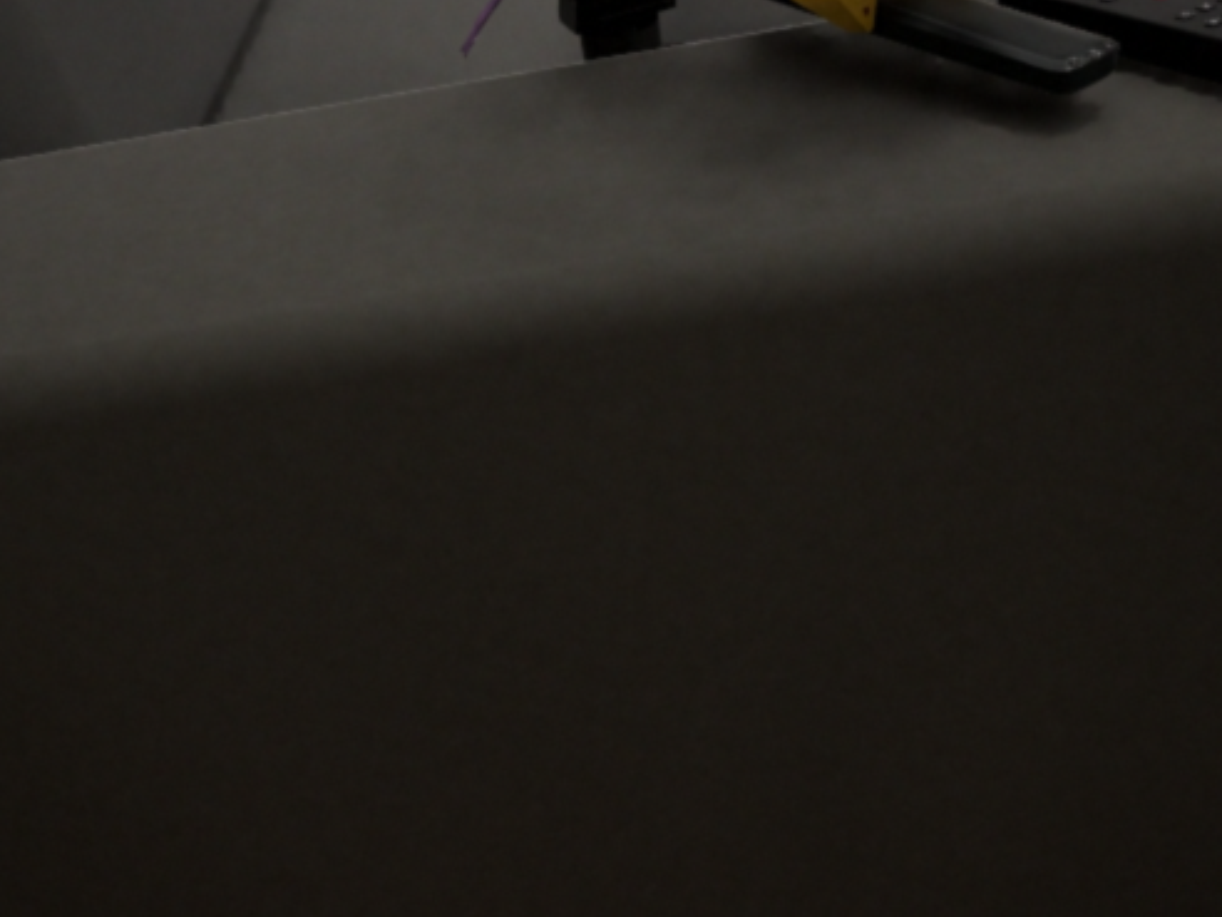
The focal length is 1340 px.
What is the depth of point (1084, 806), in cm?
69.6
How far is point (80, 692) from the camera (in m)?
0.652
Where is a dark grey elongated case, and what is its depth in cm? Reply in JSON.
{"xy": [927, 31], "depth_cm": 61.0}
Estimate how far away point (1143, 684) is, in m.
0.648
